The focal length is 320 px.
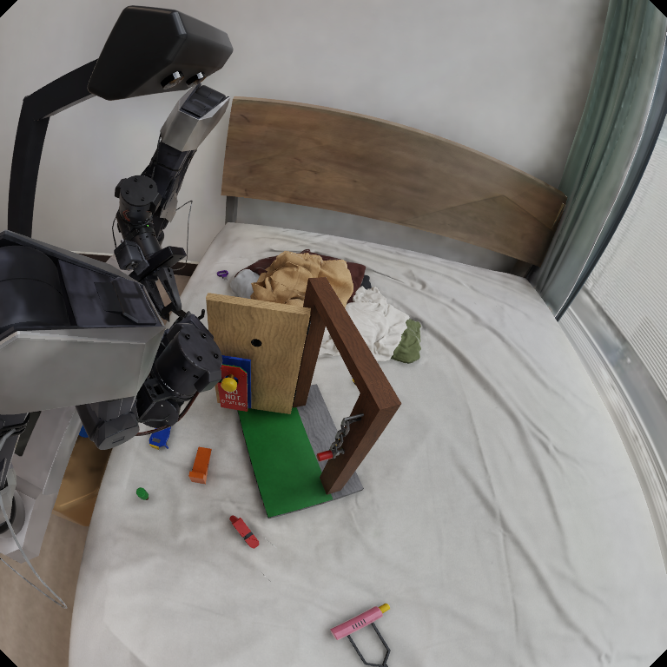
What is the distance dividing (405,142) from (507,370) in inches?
34.89

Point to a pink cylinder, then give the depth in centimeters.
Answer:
(345, 629), 33.0 centimeters

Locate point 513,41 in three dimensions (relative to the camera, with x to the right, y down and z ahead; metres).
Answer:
(0.729, -1.182, 0.734)

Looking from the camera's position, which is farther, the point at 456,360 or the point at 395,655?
the point at 456,360

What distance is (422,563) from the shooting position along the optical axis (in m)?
0.44

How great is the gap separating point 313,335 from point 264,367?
9.9 cm

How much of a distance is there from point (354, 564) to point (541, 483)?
49.5cm

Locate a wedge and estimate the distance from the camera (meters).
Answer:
[196,472], 0.467 meters

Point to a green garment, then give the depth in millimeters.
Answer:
(408,352), 797 millimeters

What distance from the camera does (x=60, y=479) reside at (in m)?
0.33

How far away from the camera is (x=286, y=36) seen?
796 millimetres

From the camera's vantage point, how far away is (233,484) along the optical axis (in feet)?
1.63

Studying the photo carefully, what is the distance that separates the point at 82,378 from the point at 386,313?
82.1cm

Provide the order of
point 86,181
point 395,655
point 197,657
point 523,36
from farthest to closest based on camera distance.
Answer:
point 86,181 > point 523,36 > point 395,655 > point 197,657

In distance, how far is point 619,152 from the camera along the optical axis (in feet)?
2.43

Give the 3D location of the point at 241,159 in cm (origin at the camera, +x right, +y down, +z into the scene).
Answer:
(-34.9, -66.3, 104.6)

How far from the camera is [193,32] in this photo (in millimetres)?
151

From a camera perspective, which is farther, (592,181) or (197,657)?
(592,181)

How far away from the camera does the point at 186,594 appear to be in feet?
1.09

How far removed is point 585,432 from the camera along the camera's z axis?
732 millimetres
